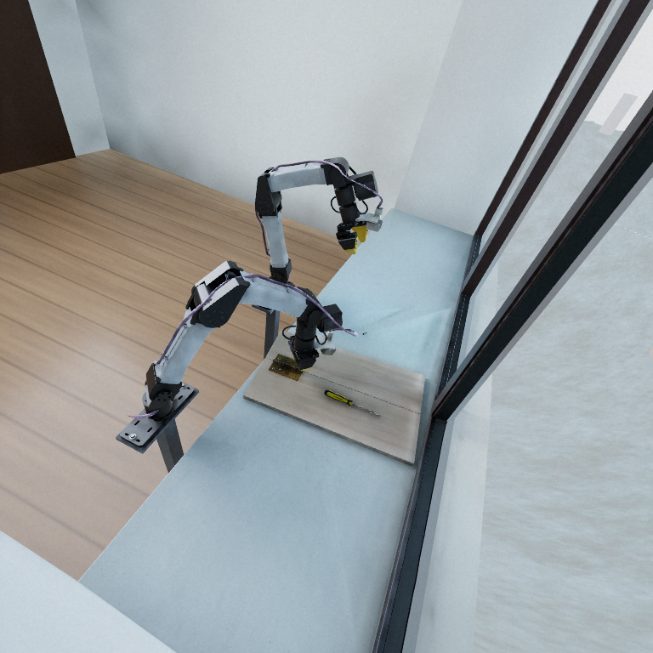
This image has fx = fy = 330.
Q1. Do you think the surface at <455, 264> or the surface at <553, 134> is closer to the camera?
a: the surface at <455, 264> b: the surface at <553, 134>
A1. b

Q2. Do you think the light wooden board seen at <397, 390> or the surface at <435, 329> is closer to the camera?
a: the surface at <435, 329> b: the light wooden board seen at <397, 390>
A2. b

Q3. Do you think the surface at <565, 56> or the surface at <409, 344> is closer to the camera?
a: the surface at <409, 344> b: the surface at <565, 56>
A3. a

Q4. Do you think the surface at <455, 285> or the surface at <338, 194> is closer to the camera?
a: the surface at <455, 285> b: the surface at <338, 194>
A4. b

